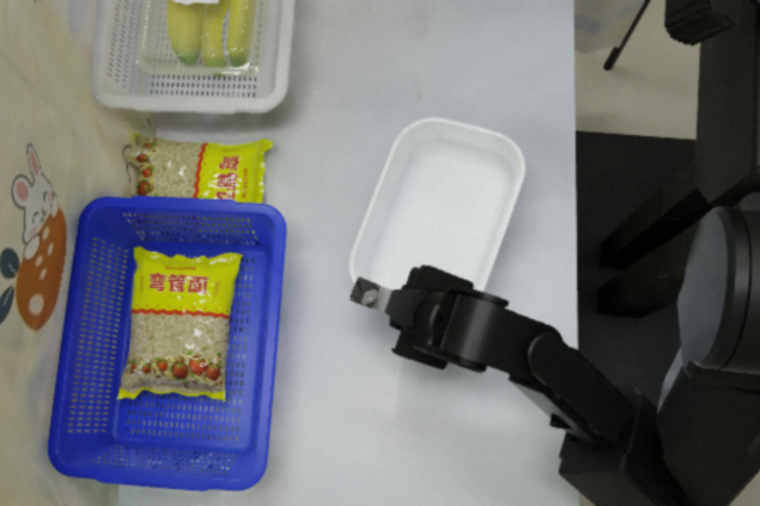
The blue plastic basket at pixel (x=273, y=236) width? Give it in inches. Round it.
11
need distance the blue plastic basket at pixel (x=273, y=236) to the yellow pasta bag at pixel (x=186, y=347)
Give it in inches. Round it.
7
